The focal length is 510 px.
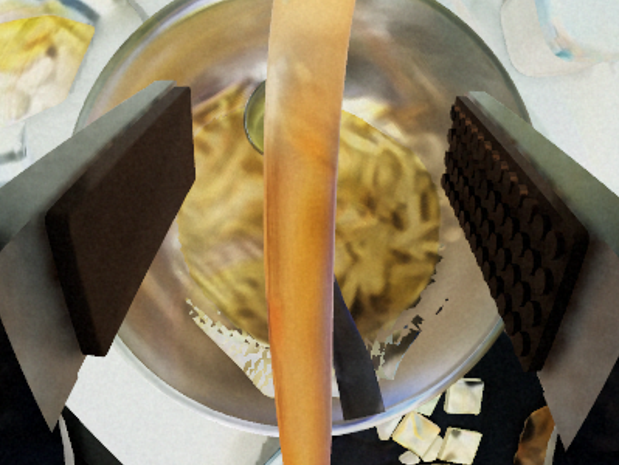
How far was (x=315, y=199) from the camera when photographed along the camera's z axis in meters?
0.14

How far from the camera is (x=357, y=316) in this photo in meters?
0.28

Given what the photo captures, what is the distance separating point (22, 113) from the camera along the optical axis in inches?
10.83

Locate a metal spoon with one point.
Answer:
[354,377]

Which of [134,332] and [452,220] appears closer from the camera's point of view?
[134,332]

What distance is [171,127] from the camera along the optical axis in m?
0.08

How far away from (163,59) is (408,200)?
0.507 ft

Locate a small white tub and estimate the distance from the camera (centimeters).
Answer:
[591, 0], 25.2 centimeters

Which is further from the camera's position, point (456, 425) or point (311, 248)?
point (456, 425)

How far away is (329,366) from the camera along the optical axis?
0.13 m

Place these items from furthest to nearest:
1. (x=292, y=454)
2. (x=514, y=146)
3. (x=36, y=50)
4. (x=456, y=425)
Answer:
1. (x=456, y=425)
2. (x=36, y=50)
3. (x=292, y=454)
4. (x=514, y=146)

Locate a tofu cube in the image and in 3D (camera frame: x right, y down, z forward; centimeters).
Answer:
(466,448), at (10.0, 14.0, 29.4)

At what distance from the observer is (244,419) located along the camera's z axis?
0.659 ft

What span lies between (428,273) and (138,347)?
157 mm

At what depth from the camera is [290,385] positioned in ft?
0.42

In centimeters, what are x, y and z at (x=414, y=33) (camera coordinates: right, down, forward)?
(5.4, -10.0, 23.8)

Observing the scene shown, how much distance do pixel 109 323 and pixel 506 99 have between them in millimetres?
215

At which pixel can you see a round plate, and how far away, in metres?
(34,82), 0.269 metres

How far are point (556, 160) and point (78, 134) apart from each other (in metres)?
0.07

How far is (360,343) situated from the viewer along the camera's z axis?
21.1cm

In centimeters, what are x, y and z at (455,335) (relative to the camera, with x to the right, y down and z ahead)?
(7.0, 5.0, 23.3)
